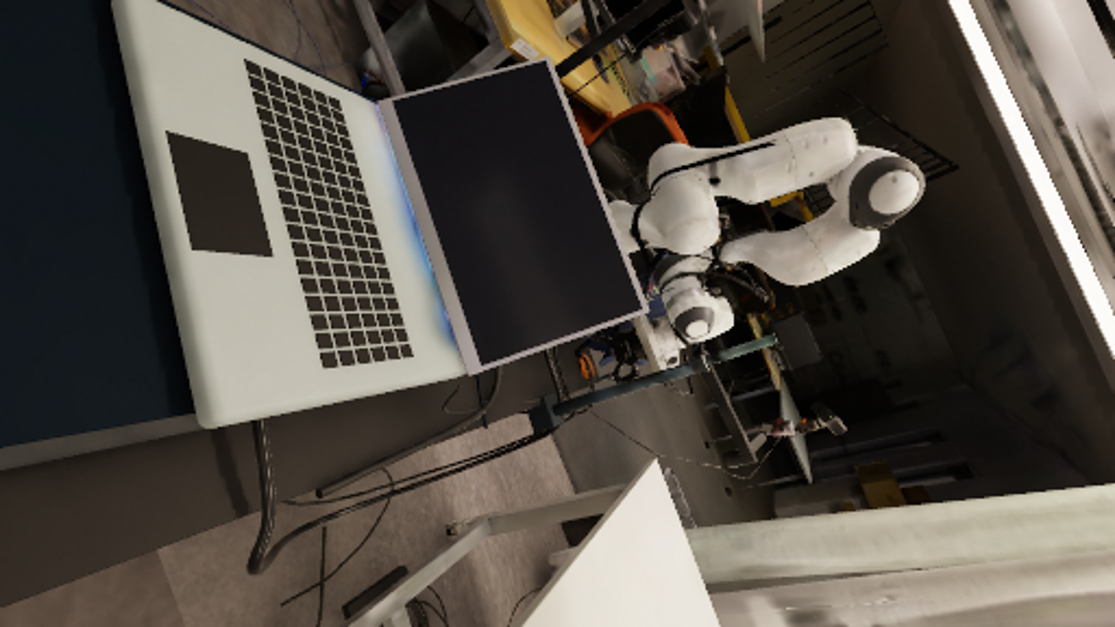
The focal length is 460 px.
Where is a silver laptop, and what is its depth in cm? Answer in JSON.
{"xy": [473, 214], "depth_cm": 61.9}
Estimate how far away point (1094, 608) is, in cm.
100.1
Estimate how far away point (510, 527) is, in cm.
140.2
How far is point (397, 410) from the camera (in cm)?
63.1
